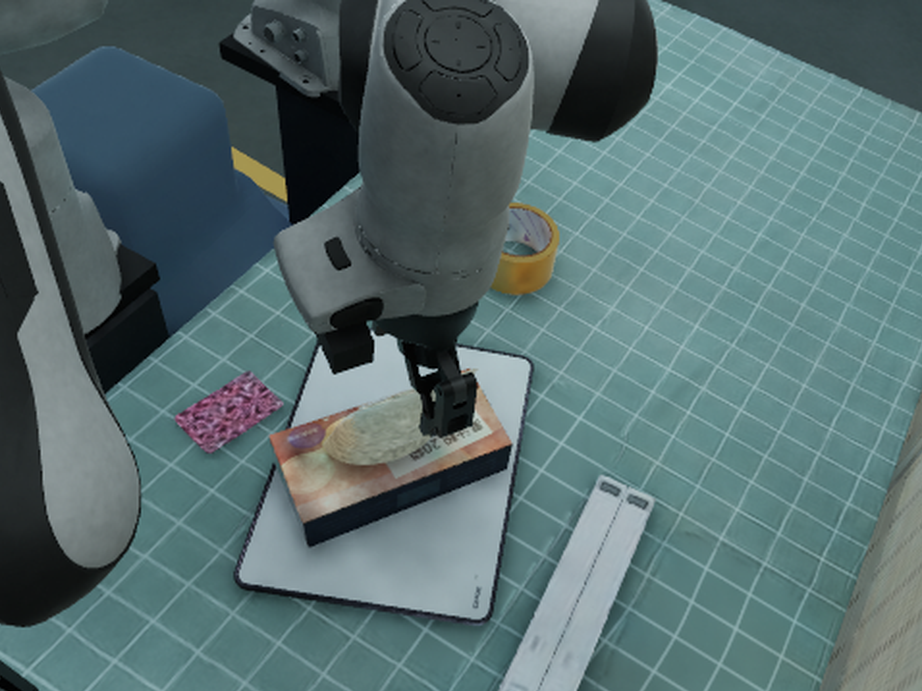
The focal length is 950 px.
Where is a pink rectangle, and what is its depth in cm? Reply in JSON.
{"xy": [240, 400], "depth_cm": 92.5}
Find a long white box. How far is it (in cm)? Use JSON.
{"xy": [600, 522], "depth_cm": 89.7}
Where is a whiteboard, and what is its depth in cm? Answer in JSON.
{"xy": [415, 576], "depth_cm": 84.2}
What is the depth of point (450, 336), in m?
0.62
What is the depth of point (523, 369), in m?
1.00
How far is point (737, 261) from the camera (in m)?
1.18
